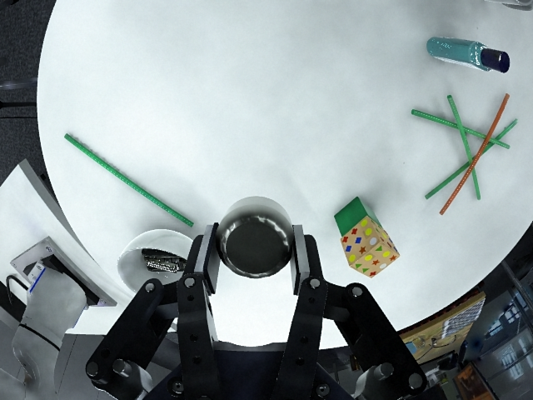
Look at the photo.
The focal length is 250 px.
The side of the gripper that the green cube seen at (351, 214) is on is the right.
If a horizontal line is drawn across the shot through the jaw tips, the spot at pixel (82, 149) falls above it.
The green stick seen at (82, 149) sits 289 mm from the camera.
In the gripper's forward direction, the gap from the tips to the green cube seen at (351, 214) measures 161 mm.
